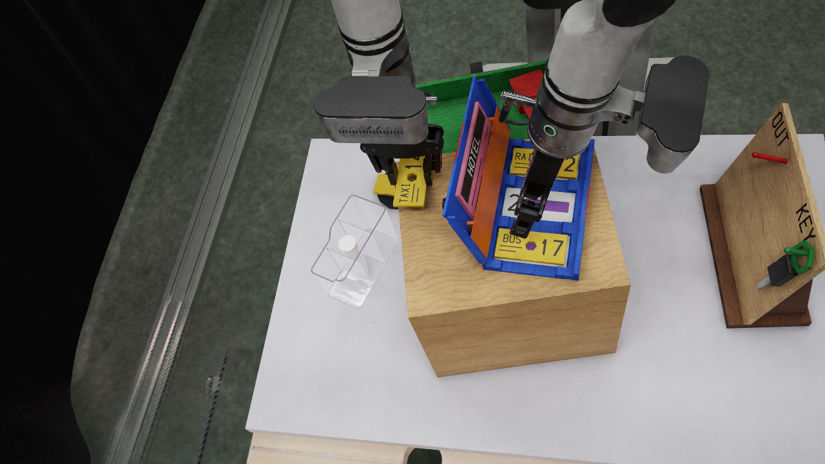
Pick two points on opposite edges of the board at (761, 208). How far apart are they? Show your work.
Real size ≈ 24.2 cm
Endpoints: (748, 142), (784, 326)
Apparent size = √((784 - 748)² + (326 - 142)²) = 187 px
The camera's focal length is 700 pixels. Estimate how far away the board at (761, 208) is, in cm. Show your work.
Depth = focal length × real size / apparent size = 700 × 24.2 / 187 = 90.6 cm
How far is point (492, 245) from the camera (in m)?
0.78
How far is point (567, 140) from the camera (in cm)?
58.8
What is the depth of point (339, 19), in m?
0.60
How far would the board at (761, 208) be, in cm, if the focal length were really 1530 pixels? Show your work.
Depth = focal length × real size / apparent size = 1530 × 24.2 / 187 = 198.0 cm
